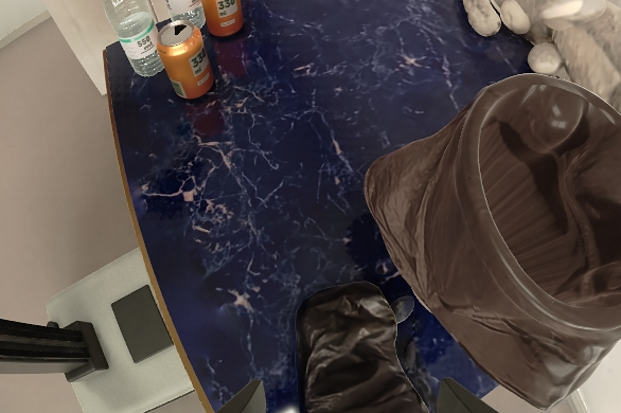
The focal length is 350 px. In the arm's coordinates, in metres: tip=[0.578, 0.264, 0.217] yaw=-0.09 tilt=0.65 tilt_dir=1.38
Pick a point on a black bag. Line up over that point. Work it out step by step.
Black bag: at (331, 371)
Spot straight below the gripper: (324, 355)
Offset right in the image ≈ 0.008 m
Offset up in the image ≈ -0.017 m
Image right, in the arm's axes = (cos(yaw), sin(yaw)) = (cos(-0.09), sin(-0.09)) = (0.996, -0.090)
Image up, in the arm's axes = (-sin(yaw), cos(yaw)) = (0.090, 0.996)
Move = offset right × image right + offset up × image up = 0.008 × (0.996, -0.090) + (-0.017) × (0.090, 0.996) = (0.006, -0.018) m
New position = tip + move = (0.578, 0.264) + (0.006, -0.018) = (0.584, 0.246) m
Distance to move = √(0.006² + (-0.018)²) = 0.019 m
Already lined up (within 0.02 m)? 0.019 < 0.02, so yes
